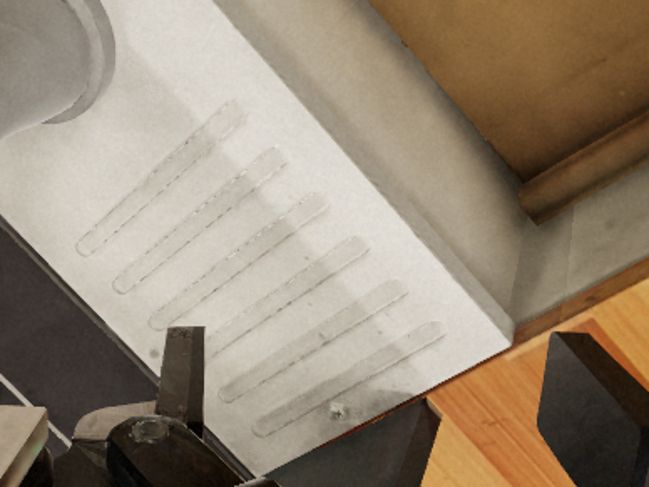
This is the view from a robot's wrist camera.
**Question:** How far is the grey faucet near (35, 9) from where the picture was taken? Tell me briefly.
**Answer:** Close to 237 millimetres.

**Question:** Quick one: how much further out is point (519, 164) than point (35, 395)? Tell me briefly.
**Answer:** Around 80 millimetres, I think.

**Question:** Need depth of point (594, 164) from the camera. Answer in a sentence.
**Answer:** The camera is 325 millimetres from point (594, 164).

